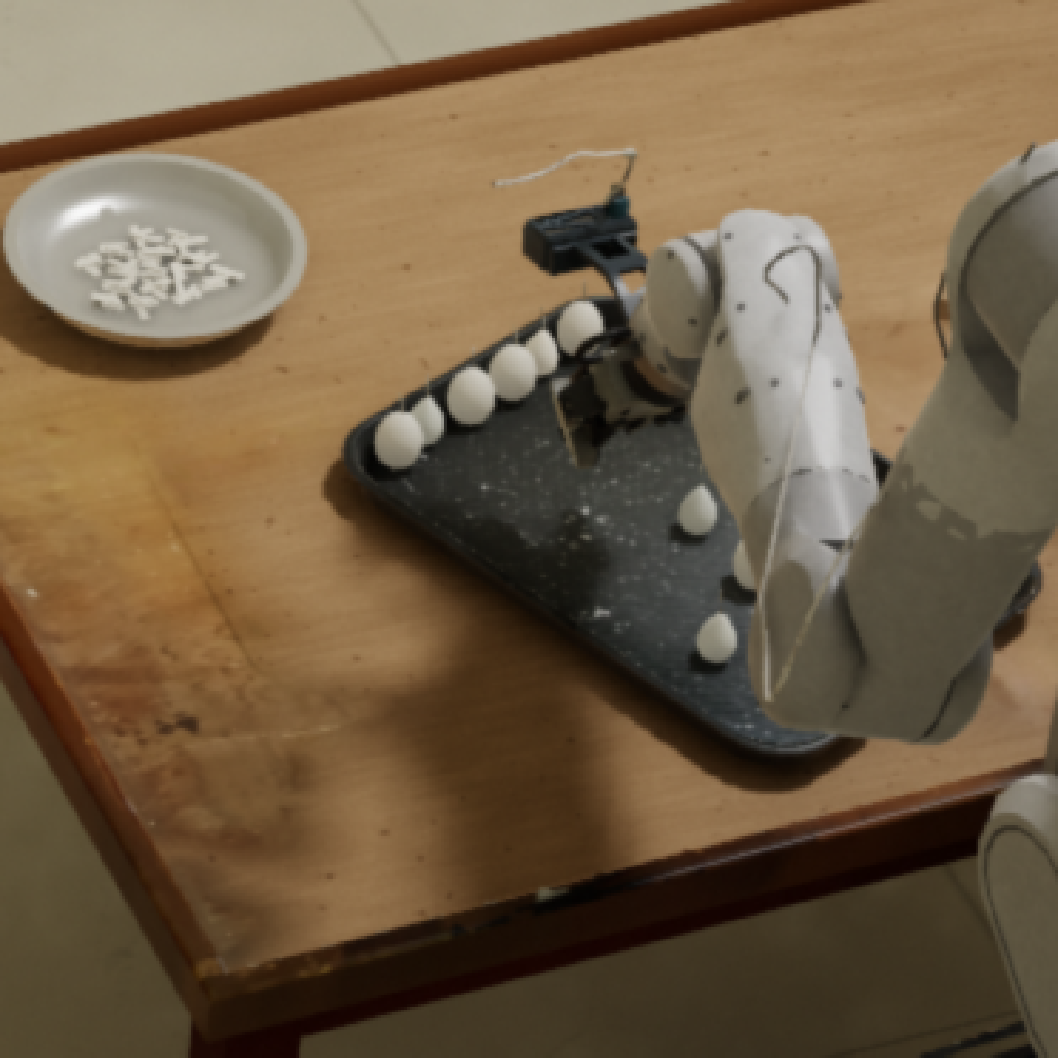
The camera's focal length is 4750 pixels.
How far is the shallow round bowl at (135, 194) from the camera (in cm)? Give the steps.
Physical span: about 21.0 cm
Edge pixels: (3, 250), (306, 250)
Apparent span = 306 - 3 = 303 px
Distance from the camera = focal length * physical span / apparent span = 4750 * 21.0 / 303 = 329.2 cm
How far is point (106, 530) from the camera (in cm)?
309.8
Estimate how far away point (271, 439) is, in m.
3.180
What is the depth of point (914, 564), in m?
2.529
